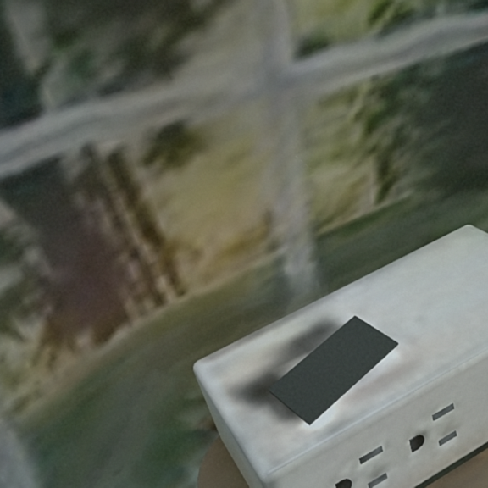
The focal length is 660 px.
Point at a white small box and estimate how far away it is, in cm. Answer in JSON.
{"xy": [357, 413], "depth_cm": 21.5}
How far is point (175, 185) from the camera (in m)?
0.24
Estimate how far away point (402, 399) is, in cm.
21.7
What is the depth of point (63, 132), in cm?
21.1
